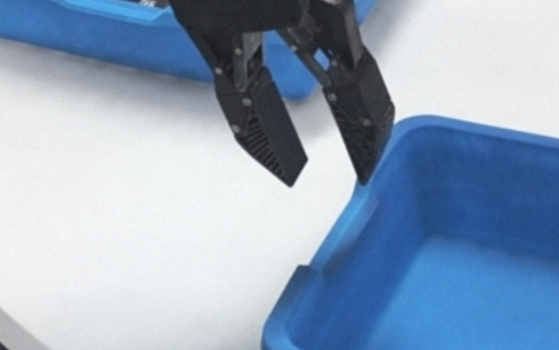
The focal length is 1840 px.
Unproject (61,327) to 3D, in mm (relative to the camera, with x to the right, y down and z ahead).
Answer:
(-135, 94, 1137)

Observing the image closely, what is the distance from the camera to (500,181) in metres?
1.145

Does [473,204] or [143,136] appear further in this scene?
[143,136]

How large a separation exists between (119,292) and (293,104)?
0.727 ft

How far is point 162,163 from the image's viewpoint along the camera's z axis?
126.1cm

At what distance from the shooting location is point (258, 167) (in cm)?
125.1

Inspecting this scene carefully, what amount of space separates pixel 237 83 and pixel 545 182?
217 millimetres

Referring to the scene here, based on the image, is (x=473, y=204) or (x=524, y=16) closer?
(x=473, y=204)

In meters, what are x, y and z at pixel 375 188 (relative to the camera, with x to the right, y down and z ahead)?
(0.058, 0.008, 1.109)

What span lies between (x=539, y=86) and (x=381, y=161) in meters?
0.231

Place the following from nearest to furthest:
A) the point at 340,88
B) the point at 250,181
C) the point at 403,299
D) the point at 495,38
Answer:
the point at 340,88 < the point at 403,299 < the point at 250,181 < the point at 495,38

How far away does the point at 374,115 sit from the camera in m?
1.018

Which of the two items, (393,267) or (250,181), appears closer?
(393,267)

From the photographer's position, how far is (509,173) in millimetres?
1140

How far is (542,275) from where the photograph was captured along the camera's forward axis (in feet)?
3.751

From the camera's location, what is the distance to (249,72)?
3.427 ft

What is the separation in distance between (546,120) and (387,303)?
0.221 meters

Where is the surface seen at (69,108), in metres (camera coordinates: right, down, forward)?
(-0.151, -0.048, 1.318)

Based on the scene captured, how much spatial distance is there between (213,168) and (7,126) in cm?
16.1

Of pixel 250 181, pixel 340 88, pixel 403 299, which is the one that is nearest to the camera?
pixel 340 88

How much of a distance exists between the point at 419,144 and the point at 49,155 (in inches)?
10.94

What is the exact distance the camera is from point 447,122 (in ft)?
3.761

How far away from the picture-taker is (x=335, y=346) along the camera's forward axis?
3.493 feet
